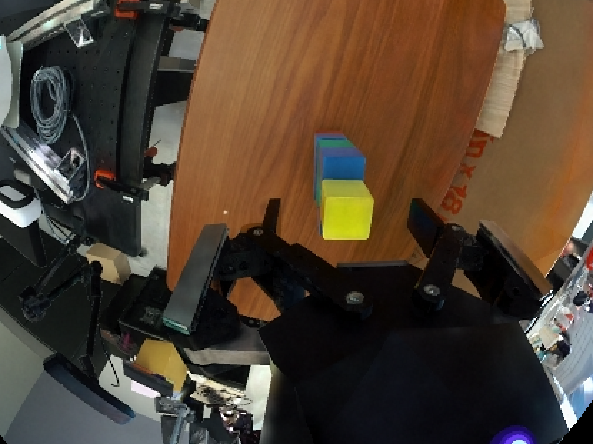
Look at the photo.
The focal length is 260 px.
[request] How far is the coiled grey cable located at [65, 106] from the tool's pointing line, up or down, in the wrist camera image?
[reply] up 8.6 cm
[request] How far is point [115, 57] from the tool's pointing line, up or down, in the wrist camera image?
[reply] up 14.1 cm
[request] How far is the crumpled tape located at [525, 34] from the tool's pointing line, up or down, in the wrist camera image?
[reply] up 18.6 cm
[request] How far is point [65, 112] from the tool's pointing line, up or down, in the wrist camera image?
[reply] up 7.7 cm
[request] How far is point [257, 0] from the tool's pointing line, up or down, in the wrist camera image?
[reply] up 17.4 cm
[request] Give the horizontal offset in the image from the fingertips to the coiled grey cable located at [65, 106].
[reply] left 39.6 cm
